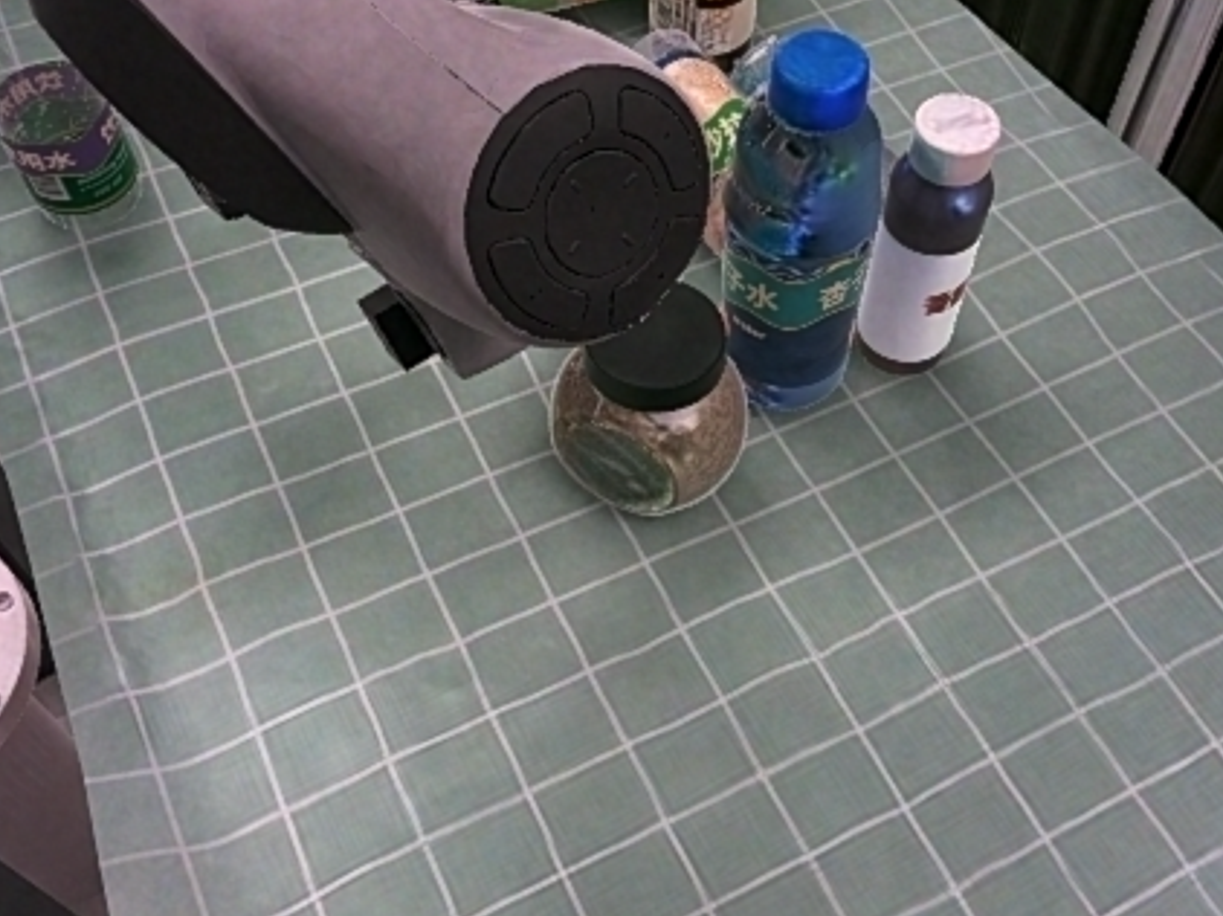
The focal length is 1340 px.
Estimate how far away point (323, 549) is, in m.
0.630
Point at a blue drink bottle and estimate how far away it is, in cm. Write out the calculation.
Pixel: (810, 276)
Edge pixels: (724, 237), (866, 261)
Size in pixels = √((866 - 724)² + (261 - 237)²) = 144 px
Actual size ≈ 6.4 cm
Distance from the camera = focal length · actual size / size in pixels = 1340 · 6.4 / 144 = 59.6 cm
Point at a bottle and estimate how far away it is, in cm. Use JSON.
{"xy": [949, 233], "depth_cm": 60.5}
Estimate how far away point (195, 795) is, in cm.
56.7
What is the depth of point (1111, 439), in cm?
68.0
